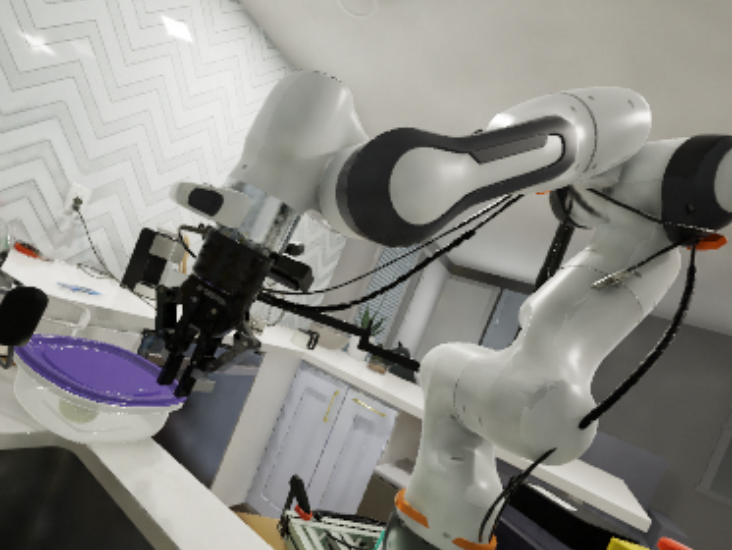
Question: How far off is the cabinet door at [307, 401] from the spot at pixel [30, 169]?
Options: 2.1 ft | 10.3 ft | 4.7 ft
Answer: 4.7 ft

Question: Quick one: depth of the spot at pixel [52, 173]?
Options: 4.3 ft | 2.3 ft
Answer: 4.3 ft

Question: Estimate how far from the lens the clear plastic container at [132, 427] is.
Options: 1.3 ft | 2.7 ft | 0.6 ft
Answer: 1.3 ft

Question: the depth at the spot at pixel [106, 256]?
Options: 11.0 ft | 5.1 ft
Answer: 5.1 ft

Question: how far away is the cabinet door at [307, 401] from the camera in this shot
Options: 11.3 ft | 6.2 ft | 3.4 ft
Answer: 6.2 ft

